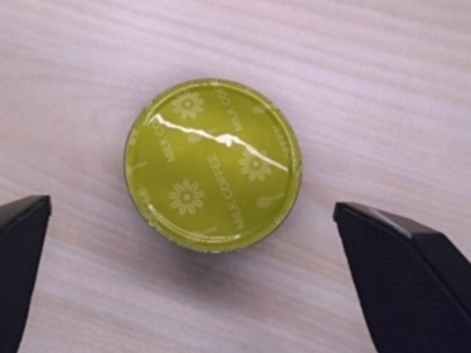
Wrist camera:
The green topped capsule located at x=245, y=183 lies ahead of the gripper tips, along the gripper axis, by 1.4 centimetres.
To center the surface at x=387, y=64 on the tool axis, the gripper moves 8.4 centimetres right and 1.5 centimetres up.
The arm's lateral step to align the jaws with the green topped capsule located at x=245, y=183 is 1.5 centimetres right.
